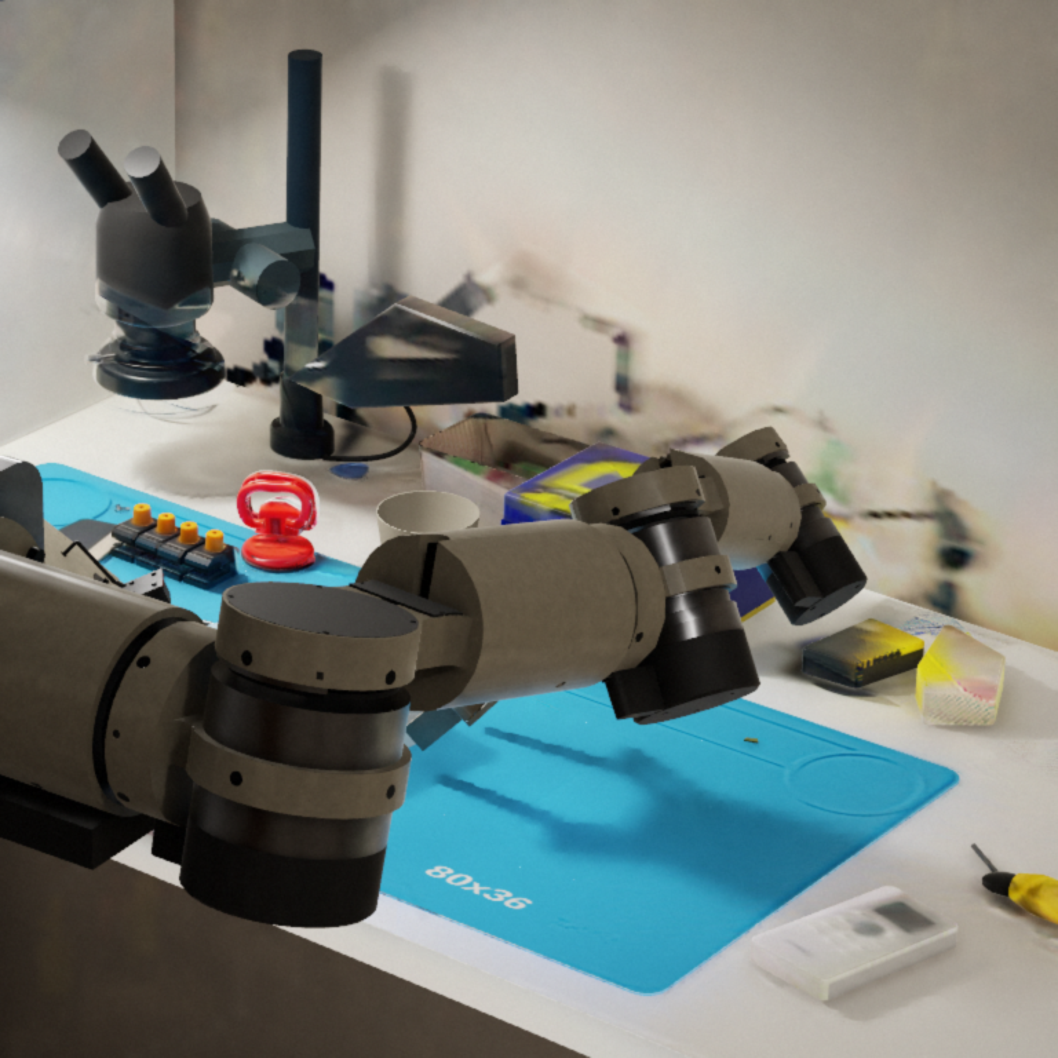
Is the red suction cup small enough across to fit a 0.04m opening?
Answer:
no
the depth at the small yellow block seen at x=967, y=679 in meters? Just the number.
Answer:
3.0
